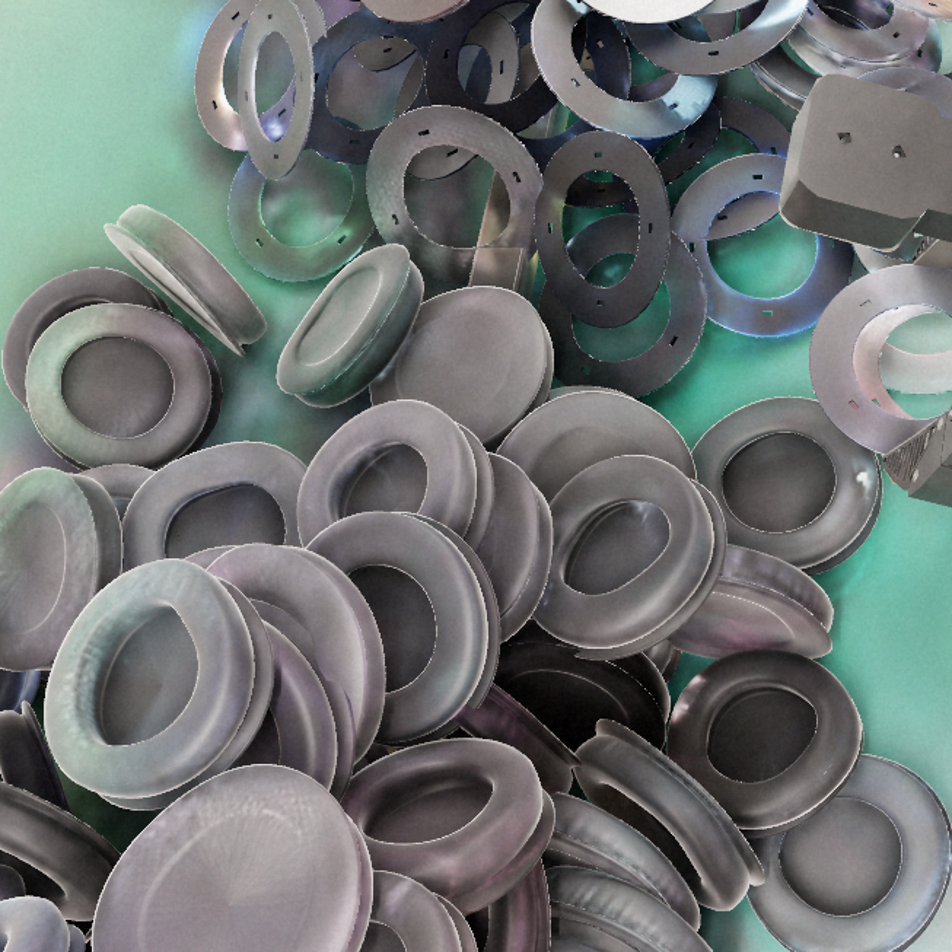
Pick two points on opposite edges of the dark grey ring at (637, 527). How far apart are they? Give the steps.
True span: about 9.4 cm
Edge pixels: (618, 658), (648, 456)
Span in pixels = sqrt((648 - 618)^2 + (658 - 456)^2) = 204 px
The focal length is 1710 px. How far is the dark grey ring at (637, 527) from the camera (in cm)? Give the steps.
Depth = focal length * true span / span in pixels = 1710 * 9.4 / 204 = 78.8 cm
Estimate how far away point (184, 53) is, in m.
0.996
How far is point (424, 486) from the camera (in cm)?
75.8
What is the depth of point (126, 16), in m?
1.012
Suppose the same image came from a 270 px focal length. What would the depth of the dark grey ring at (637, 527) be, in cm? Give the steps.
Depth = focal length * true span / span in pixels = 270 * 9.4 / 204 = 12.4 cm
